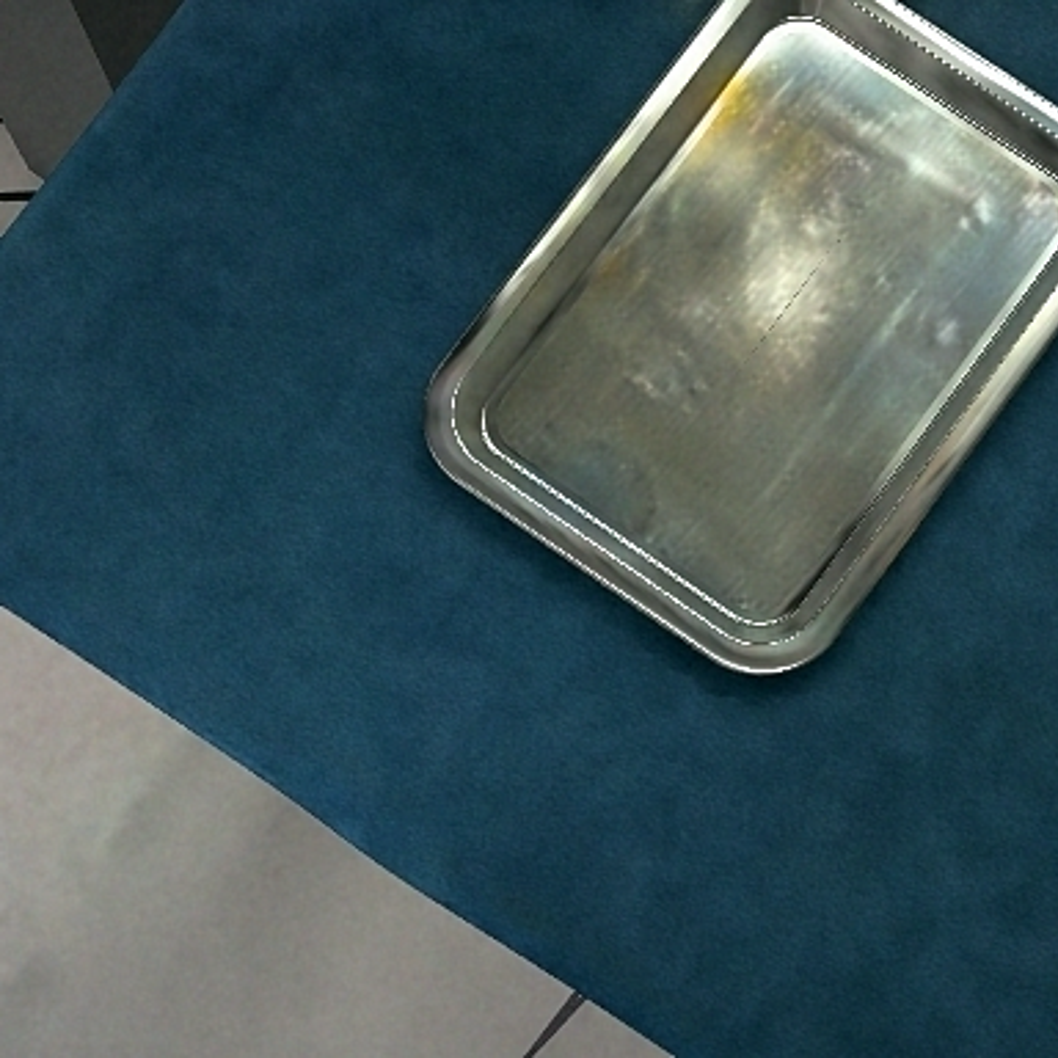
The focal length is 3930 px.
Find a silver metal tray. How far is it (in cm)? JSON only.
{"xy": [748, 464], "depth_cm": 149.7}
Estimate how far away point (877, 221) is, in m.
1.520
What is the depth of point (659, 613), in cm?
146.9
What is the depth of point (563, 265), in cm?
151.0
